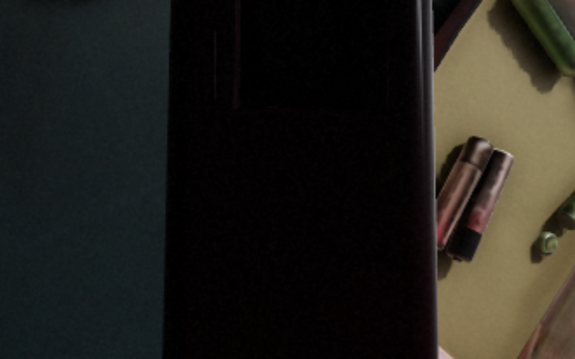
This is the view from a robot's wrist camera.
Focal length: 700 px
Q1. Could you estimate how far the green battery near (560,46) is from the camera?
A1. approximately 27.1 cm

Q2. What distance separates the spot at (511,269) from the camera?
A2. approximately 28.1 cm

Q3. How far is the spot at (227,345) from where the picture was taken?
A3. approximately 11.0 cm

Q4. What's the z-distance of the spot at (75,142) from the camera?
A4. approximately 20.1 cm

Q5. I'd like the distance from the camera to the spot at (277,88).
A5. approximately 13.1 cm

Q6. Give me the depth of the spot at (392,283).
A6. approximately 11.2 cm

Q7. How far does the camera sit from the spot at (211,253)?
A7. approximately 11.3 cm

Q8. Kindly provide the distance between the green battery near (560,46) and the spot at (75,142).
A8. approximately 18.3 cm

